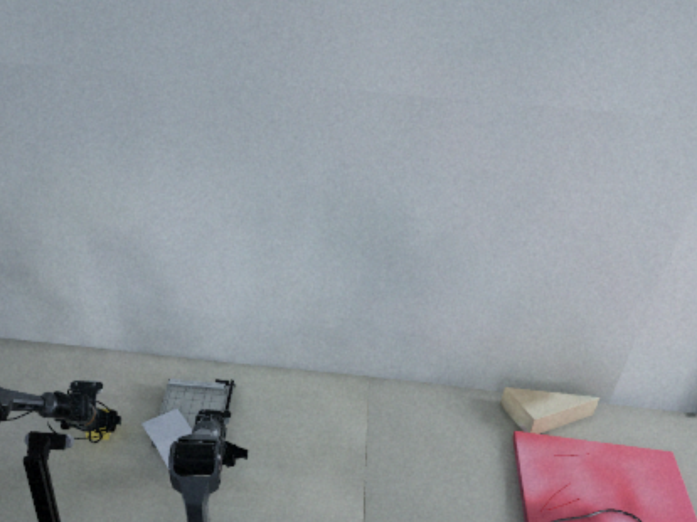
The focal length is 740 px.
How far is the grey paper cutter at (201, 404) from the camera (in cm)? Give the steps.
Actual span ≈ 17.9 cm
Edges: (162, 404), (226, 404)
Span in the image = 226 − 162 = 64 px
Depth = focal length × actual span / span in the image = 740 × 17.9 / 64 = 207.0 cm
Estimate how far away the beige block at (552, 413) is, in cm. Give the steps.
Actual span ≈ 23.2 cm
Edges: (503, 408), (585, 417)
Span in the image = √((585 − 503)² + (417 − 408)²) = 82 px
Depth = focal length × actual span / span in the image = 740 × 23.2 / 82 = 209.4 cm
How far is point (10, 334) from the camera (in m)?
2.295
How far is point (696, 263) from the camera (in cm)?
187.2
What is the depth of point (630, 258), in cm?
189.4
